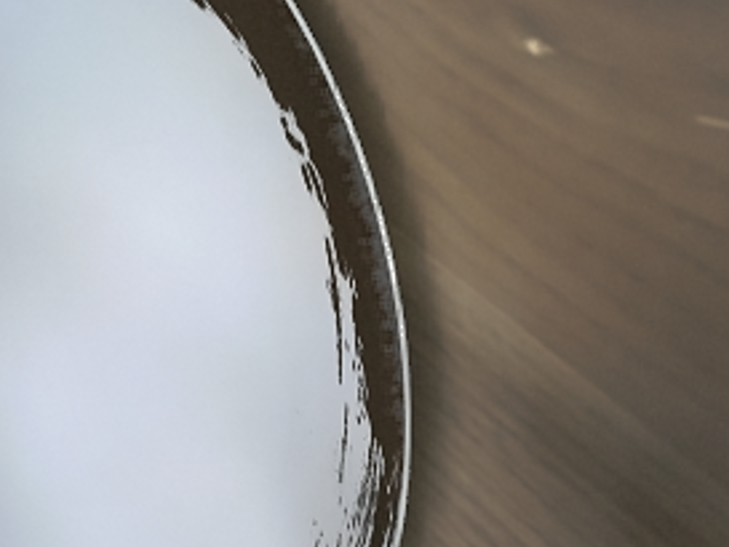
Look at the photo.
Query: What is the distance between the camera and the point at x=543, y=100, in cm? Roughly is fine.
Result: 18 cm
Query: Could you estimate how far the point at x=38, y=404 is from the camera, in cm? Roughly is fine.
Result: 28 cm
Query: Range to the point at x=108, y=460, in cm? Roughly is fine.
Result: 27 cm
